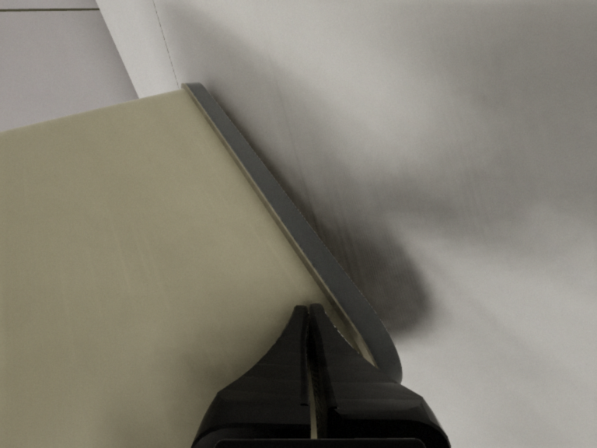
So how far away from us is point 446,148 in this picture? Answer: about 3.5 in
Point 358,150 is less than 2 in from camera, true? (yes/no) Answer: no
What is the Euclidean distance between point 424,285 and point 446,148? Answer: about 3.2 in
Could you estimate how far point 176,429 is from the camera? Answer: about 3.7 in
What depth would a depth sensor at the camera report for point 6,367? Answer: about 3.9 in
